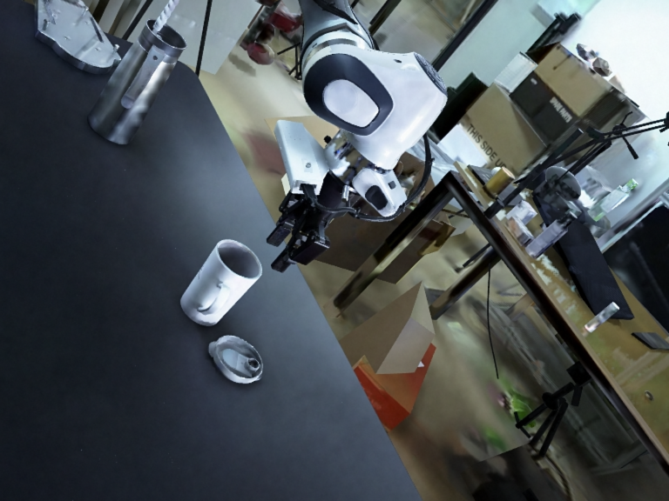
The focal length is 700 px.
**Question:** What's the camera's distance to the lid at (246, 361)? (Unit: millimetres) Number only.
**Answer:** 1114

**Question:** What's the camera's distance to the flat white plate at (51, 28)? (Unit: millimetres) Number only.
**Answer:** 1461

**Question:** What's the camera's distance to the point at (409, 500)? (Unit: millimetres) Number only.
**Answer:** 1157

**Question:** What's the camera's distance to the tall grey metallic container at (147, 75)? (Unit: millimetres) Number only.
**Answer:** 1232

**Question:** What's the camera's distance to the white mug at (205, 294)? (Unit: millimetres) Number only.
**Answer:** 1100

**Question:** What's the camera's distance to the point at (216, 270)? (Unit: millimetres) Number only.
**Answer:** 1077

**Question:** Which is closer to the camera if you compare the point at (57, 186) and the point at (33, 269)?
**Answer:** point at (33, 269)

